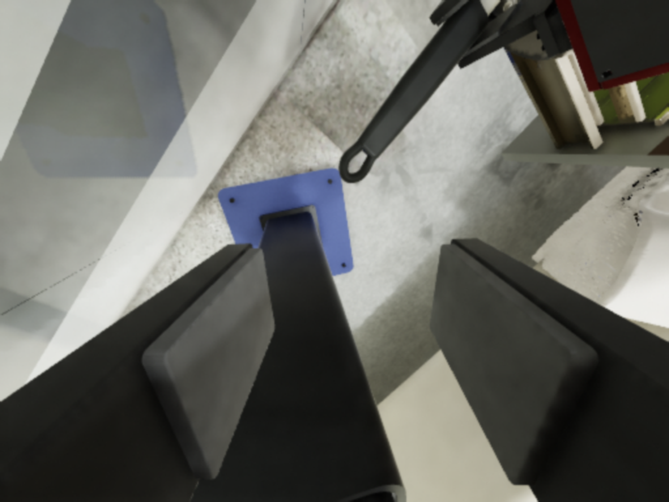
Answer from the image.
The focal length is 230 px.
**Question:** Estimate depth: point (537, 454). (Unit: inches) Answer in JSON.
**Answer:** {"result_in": 1.3}

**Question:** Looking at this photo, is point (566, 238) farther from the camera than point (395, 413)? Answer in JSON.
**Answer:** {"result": false}

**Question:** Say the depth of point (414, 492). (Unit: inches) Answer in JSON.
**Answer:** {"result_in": 24.9}

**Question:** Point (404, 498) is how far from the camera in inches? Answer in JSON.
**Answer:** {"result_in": 6.3}

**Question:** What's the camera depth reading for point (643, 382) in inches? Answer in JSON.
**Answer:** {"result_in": 0.8}

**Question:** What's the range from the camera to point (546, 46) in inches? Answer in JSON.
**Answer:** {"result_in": 5.6}

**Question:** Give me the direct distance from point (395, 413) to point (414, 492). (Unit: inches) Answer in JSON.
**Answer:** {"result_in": 7.6}

